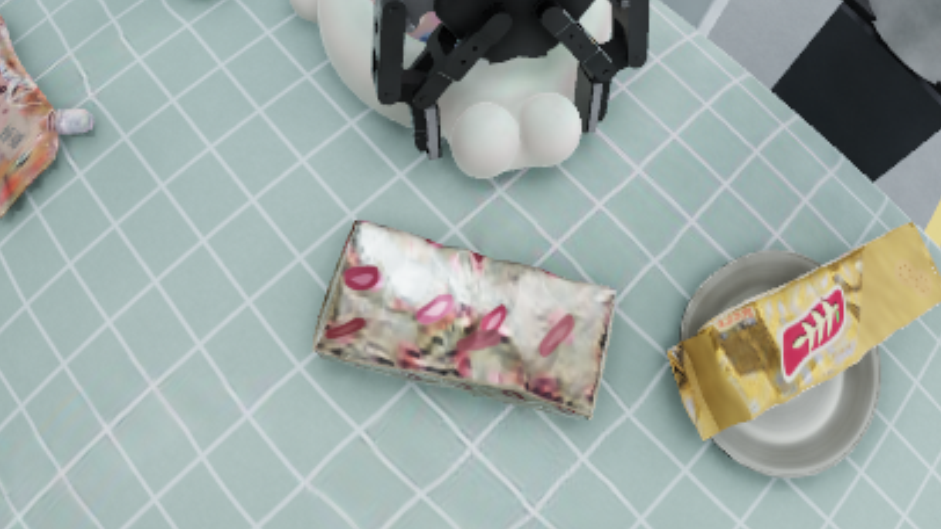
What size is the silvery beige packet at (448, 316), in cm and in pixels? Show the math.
Physical size ≈ 14.7 cm
Edges: (329, 285), (604, 357)
Size in the image = √((604 − 329)² + (357 − 285)²) = 284 px
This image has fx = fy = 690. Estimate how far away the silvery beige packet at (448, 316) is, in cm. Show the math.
Depth = focal length × physical size / size in the image = 690 × 14.7 / 284 = 35.7 cm
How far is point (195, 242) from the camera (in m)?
0.367
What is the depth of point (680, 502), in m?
0.366
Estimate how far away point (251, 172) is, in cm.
38.9
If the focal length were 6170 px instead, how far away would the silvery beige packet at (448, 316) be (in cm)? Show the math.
Depth = focal length × physical size / size in the image = 6170 × 14.7 / 284 = 319.4 cm
